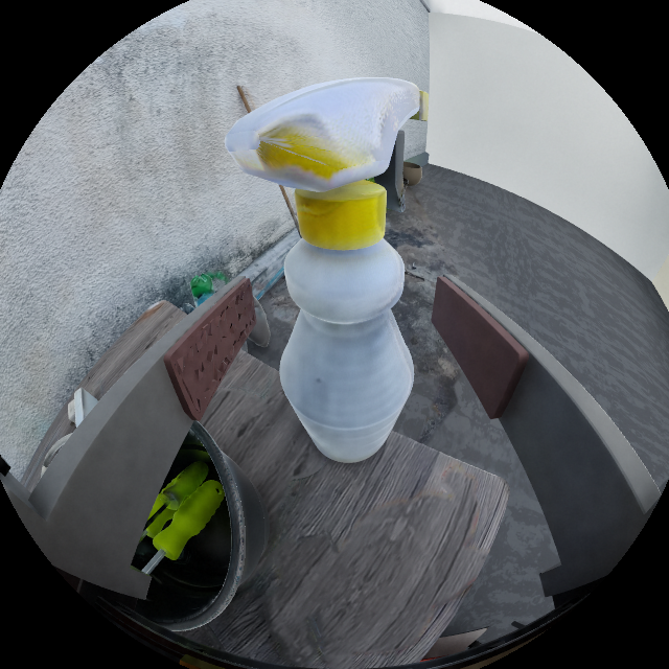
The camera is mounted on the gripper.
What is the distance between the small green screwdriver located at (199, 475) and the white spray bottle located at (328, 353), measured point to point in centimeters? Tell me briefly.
About 18.9 cm, straight-line.
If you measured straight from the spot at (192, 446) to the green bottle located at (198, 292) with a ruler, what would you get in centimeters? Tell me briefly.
Somewhere around 81.1 cm.
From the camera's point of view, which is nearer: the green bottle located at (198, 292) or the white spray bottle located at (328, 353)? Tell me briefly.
The white spray bottle is in front.
